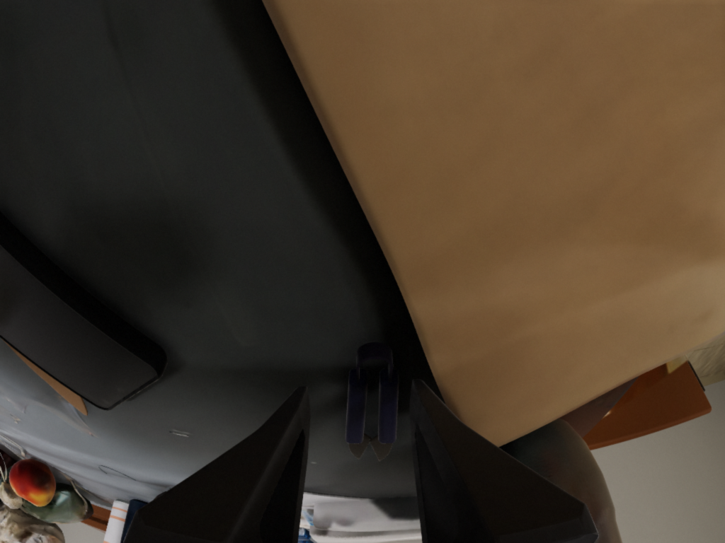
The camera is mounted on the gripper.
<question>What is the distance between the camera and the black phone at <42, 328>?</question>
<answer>4.3 inches.</answer>
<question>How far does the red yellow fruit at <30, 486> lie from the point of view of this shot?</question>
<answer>10.9 inches.</answer>
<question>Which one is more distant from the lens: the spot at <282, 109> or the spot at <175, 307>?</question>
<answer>The spot at <175, 307>.</answer>
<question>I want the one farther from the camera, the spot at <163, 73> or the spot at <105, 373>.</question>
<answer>The spot at <105, 373>.</answer>
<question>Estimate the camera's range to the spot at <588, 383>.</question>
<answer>4.5 inches.</answer>
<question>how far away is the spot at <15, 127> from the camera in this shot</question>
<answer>2.7 inches.</answer>
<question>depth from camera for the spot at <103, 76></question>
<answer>2.5 inches.</answer>
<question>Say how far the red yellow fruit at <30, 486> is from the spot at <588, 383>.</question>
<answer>23.1 inches.</answer>
